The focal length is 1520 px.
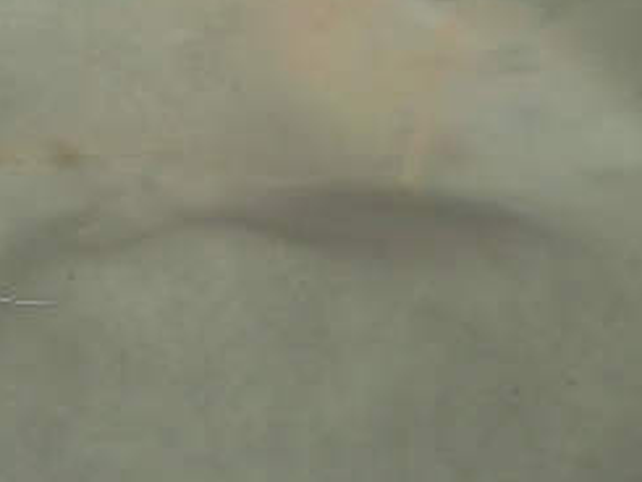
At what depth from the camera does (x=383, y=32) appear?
279.3 cm

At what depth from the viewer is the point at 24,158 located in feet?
8.417

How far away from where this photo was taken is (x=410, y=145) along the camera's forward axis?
276.9 cm

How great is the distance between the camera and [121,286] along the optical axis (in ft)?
8.447

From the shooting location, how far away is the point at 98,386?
253.6 cm

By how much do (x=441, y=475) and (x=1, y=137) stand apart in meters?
0.944

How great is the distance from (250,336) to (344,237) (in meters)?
0.246

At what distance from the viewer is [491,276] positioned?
2.769 metres

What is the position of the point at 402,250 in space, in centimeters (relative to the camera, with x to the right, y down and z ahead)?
(14.6, 1.6, 272.8)

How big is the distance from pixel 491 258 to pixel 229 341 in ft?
1.678

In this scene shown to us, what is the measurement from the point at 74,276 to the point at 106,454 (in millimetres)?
293

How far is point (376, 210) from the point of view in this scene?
2.727m

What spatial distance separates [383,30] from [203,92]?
0.366 m

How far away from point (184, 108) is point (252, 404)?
0.521 m

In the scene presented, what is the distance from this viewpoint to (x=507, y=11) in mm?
2876

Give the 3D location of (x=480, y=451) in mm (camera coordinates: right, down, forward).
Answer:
(283, 372, 2704)

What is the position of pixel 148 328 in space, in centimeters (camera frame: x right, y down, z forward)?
(-28.4, 14.4, 257.5)

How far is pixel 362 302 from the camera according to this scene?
269.0cm
